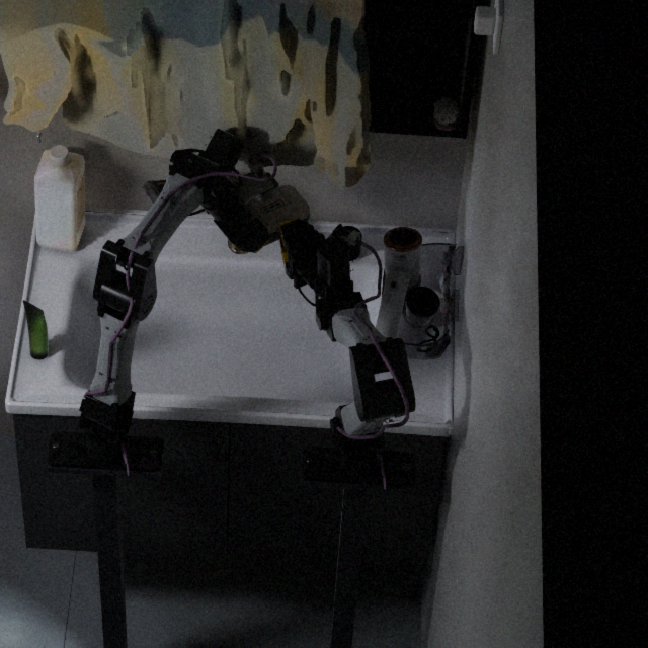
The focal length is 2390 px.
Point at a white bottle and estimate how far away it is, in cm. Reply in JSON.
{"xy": [61, 213], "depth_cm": 453.6}
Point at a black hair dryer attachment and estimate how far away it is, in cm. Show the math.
Position in the image: (424, 293)
Opposite edges: (423, 286), (423, 323)
Size in the image = 323 − 286 = 37 px
True size ≈ 6.9 cm
Depth = focal length × true size ÷ size in the image = 2390 × 6.9 ÷ 37 = 445.7 cm
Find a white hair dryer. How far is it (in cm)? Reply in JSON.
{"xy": [402, 276], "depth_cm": 439.3}
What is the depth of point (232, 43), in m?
4.096
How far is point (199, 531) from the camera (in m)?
4.714
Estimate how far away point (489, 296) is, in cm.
371.4
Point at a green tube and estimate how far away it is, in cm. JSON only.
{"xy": [38, 322], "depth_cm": 438.2}
